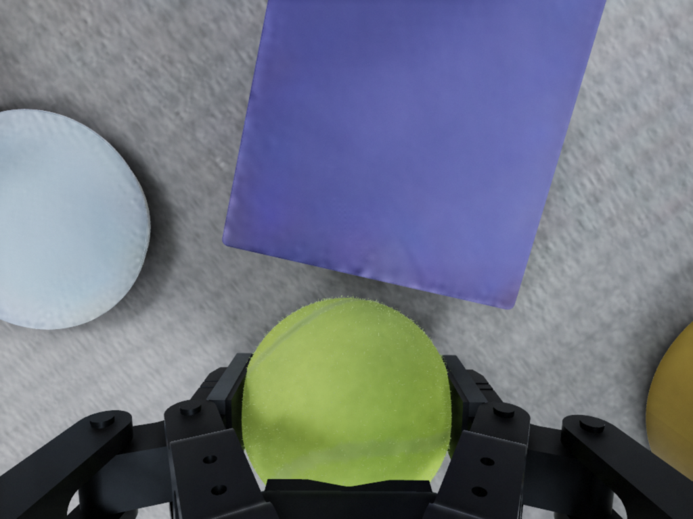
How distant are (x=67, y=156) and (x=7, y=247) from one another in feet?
0.129

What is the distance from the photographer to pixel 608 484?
88 mm

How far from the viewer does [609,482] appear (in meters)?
0.087

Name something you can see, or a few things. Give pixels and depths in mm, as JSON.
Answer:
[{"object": "tennis ball", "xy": [341, 367], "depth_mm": 113}]

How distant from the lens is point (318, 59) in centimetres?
9.2

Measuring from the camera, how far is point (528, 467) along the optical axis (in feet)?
0.334

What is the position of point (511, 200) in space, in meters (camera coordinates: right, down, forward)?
(0.037, -0.013, 0.098)

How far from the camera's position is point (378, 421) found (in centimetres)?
10.9

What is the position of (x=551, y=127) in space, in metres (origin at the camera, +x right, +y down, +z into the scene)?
(0.044, -0.028, 0.095)

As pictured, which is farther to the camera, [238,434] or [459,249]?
[238,434]

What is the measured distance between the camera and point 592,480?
0.320 feet

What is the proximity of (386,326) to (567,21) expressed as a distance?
0.272 ft

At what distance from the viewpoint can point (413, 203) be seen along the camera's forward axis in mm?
98

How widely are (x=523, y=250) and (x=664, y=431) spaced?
126 mm

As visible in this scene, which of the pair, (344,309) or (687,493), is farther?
(344,309)

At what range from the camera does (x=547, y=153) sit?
0.317 feet

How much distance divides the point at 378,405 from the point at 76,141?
0.433 feet

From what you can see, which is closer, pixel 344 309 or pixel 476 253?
pixel 476 253
